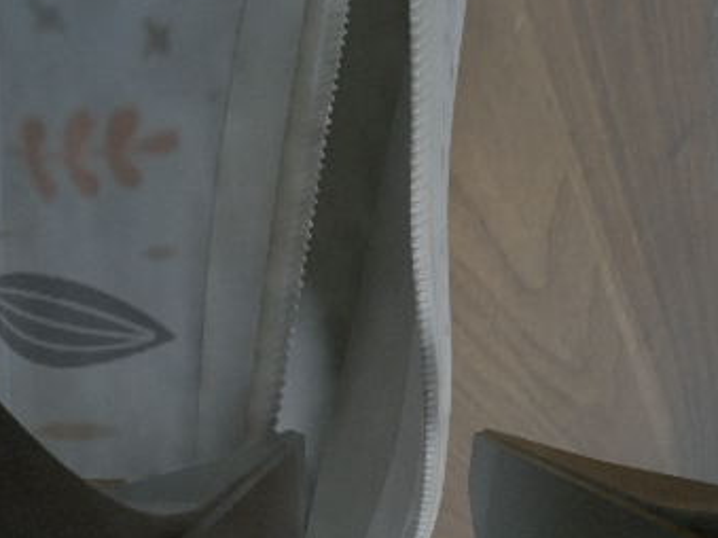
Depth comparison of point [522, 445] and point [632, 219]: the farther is point [632, 219].
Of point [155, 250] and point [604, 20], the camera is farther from point [604, 20].
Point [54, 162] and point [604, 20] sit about 15.3cm from each other.
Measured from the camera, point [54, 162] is 8.8cm away.
